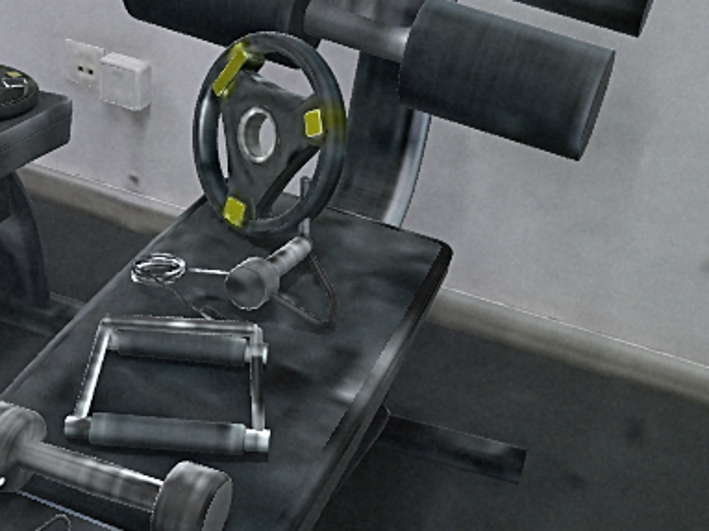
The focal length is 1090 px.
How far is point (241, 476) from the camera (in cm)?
106.4
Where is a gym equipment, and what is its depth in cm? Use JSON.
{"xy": [261, 272], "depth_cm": 125.7}
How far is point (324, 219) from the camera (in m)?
1.517
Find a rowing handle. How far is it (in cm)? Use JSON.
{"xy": [189, 343], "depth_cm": 117.9}
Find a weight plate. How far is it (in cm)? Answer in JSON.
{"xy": [236, 80], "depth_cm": 140.9}
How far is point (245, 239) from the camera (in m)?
1.434
